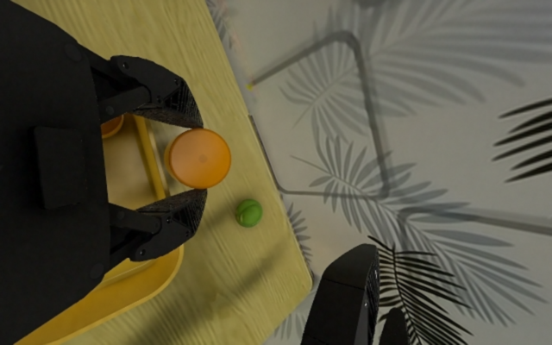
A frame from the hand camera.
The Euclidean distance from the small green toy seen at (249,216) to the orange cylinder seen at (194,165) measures 15.8cm.
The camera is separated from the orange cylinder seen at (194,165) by 18.2cm.
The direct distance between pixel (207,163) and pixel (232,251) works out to 20.9cm.
